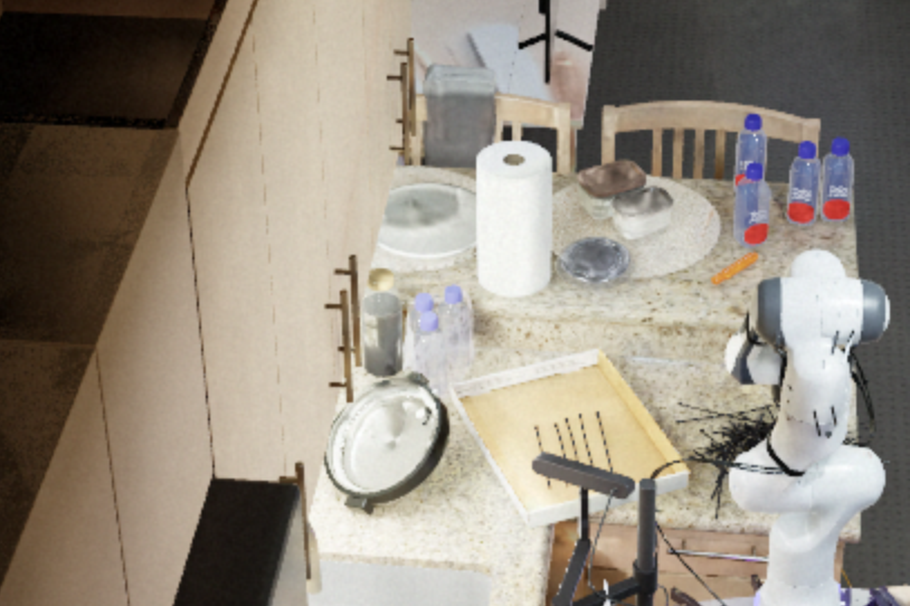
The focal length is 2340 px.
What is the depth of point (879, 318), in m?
3.726
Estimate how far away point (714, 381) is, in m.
4.652
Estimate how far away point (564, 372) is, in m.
4.690
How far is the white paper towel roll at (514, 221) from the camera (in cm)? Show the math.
True span ~ 31.6 cm
Edge pixels: (514, 140), (514, 296)
Span in pixels = 296 - 140 = 156 px
Distance = focal length * true span / span in pixels = 2340 * 31.6 / 156 = 474.0 cm
